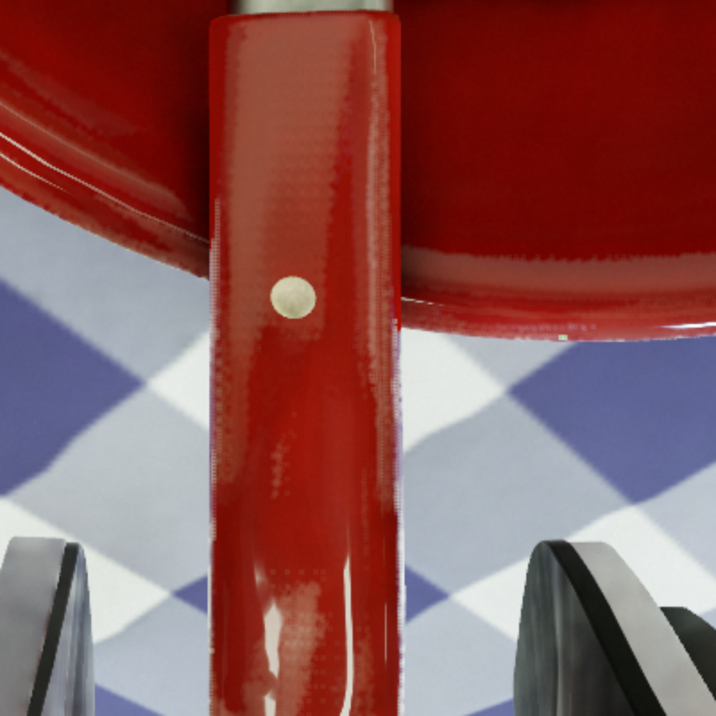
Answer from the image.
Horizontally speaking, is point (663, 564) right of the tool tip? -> Yes
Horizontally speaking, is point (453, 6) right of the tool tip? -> Yes
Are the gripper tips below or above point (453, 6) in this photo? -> Below
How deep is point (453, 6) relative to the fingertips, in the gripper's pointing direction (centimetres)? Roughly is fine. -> 3 centimetres
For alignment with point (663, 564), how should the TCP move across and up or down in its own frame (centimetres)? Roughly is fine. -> Right by 8 centimetres / down by 6 centimetres
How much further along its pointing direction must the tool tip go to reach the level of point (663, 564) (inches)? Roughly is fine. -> 4 inches
